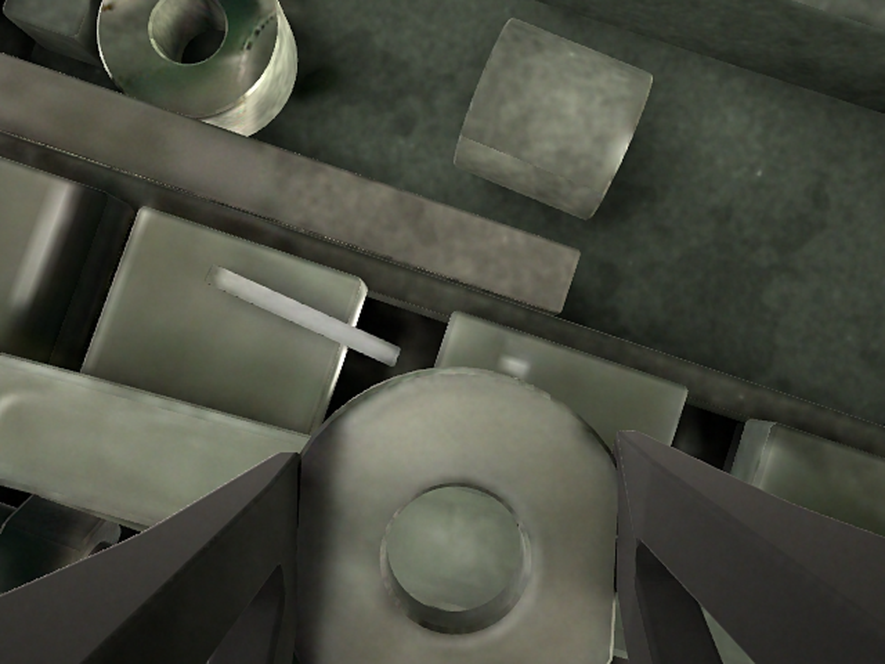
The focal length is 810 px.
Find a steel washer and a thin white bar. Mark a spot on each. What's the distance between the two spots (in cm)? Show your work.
Steel washer: at (531, 620), depth ~ 9.9 cm
Thin white bar: at (322, 324), depth ~ 14.4 cm
Offset in the image plane ~ 4.9 cm
Depth offset = 14.4 - 9.9 = 4.5 cm
Straight-line distance = sqrt(offset in the image plane**2 + depth offset**2) = sqrt(4.9**2 + 4.5**2) = 6.7 cm
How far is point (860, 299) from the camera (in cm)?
19.3
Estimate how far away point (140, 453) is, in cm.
13.7
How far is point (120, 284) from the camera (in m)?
0.15
